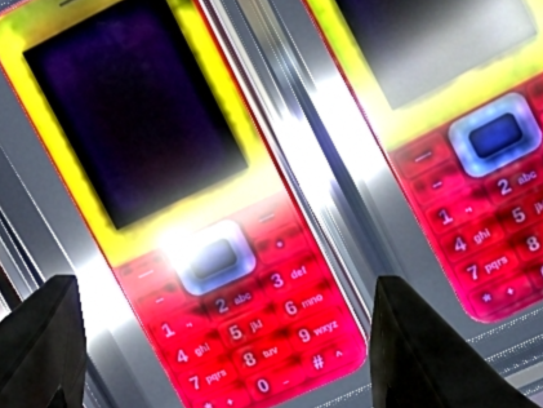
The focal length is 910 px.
please estimate depth for the spot at x=325, y=7
A) 22 cm
B) 34 cm
A) 22 cm
Who's closer to the camera, the spot at x=183, y=40 or the spot at x=43, y=363?
A) the spot at x=183, y=40
B) the spot at x=43, y=363
B) the spot at x=43, y=363
Under 40 cm from the camera, the spot at x=464, y=253?
A) Yes
B) No
A) Yes
what is distance between the spot at x=84, y=116 and the spot at x=43, y=363
A) 47 cm
B) 25 cm
C) 7 cm
D) 14 cm
D) 14 cm
I need to know: is the spot at x=306, y=333 over 13 cm from the camera?
A) Yes
B) No
A) Yes
distance from camera to the spot at x=84, y=116?
A) 23 cm
B) 90 cm
C) 57 cm
D) 36 cm
A) 23 cm
Is the spot at x=192, y=376 more than 40 cm from where the picture was taken?
A) No
B) Yes
A) No
